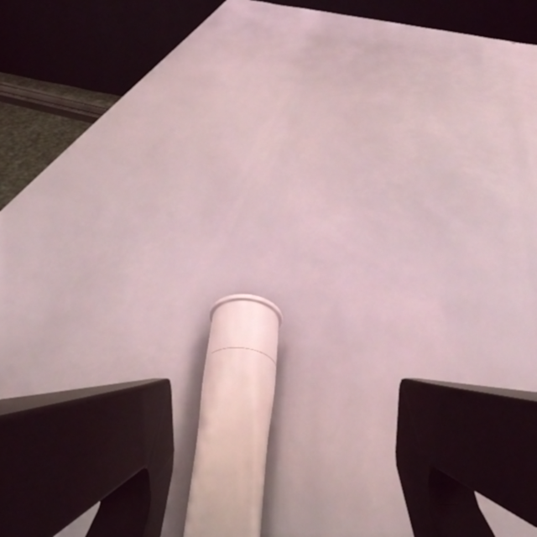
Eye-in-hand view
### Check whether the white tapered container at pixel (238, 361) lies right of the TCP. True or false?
false

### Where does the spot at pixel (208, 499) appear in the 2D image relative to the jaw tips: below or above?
below

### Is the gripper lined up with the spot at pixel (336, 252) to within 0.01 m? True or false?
false

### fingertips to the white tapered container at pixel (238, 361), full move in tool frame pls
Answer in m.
0.012 m to the left / 0.019 m down / 0.068 m forward

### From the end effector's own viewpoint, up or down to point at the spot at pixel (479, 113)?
up

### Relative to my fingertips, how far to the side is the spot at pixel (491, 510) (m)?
0.063 m to the right

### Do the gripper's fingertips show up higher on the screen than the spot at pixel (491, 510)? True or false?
true

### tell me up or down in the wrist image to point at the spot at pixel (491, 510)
down

